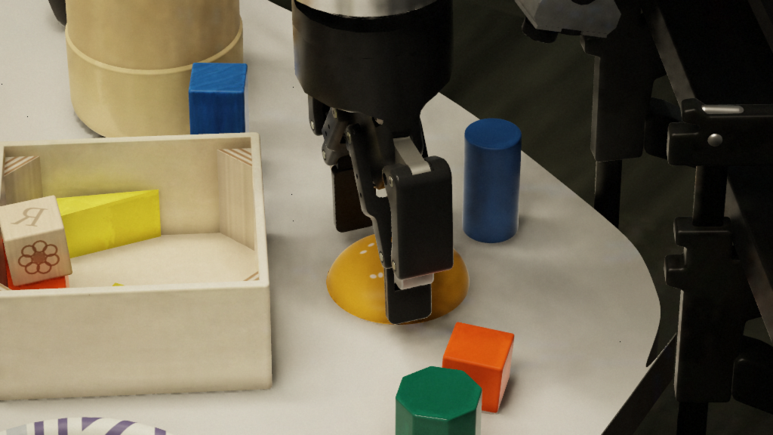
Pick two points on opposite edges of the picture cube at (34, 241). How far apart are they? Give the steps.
Real span ~ 3.9 cm
Edge pixels: (26, 200), (43, 280)
Apparent span = sqrt((43 - 26)**2 + (280 - 200)**2) = 82 px
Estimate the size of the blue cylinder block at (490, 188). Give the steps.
Real span ~ 6.5 cm
Edge pixels: (489, 243), (493, 118)
Apparent span = sqrt((493 - 489)**2 + (243 - 118)**2) = 125 px
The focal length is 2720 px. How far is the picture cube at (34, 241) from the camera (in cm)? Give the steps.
Distance from the camera = focal length * real span / apparent span = 2720 * 3.9 / 82 = 129.4 cm
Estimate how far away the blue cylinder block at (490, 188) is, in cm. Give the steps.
Distance from the camera = focal length * real span / apparent span = 2720 * 6.5 / 125 = 141.4 cm
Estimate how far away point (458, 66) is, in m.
2.95
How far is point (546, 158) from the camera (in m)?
2.80
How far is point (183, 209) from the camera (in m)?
1.39
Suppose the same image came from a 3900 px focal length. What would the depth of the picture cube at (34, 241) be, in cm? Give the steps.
Distance from the camera = focal length * real span / apparent span = 3900 * 3.9 / 82 = 185.5 cm
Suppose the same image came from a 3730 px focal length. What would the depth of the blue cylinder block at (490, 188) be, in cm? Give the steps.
Distance from the camera = focal length * real span / apparent span = 3730 * 6.5 / 125 = 194.0 cm
